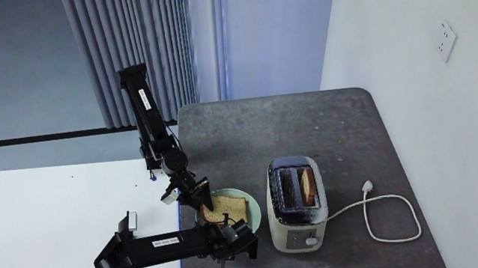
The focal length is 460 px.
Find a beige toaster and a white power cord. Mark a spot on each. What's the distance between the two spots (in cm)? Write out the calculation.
Beige toaster: pixel (293, 217), depth ~ 129.2 cm
White power cord: pixel (367, 186), depth ~ 151.6 cm
Offset across the image ~ 29.7 cm
Depth offset = 151.6 - 129.2 = 22.4 cm
Straight-line distance = sqrt(offset across the image**2 + depth offset**2) = sqrt(29.7**2 + 22.4**2) = 37.2 cm
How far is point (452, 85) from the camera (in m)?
1.225
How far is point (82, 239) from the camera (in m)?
1.507
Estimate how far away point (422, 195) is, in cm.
146.5
